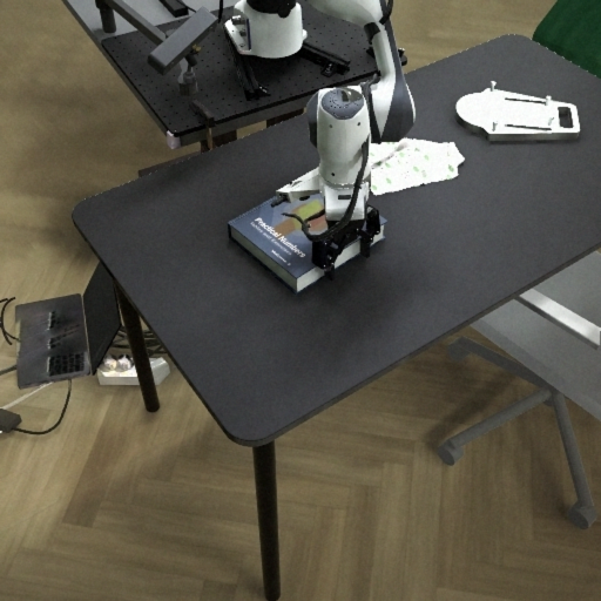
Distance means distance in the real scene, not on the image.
The vector from the spot at pixel 369,378 to the spot at pixel 461,350 has a length of 3 feet.
The actual distance between the spot at pixel 195,186 and the metal plate located at 474,115 is close to 2 feet.
Between the spot at pixel 461,350 and the metal plate located at 474,115, the nearer to the camera turns out to be the metal plate located at 474,115.
The extra depth of the spot at pixel 498,52 over the spot at pixel 456,276 is 2 feet.
The image puts the spot at pixel 195,186 at a depth of 5 feet.
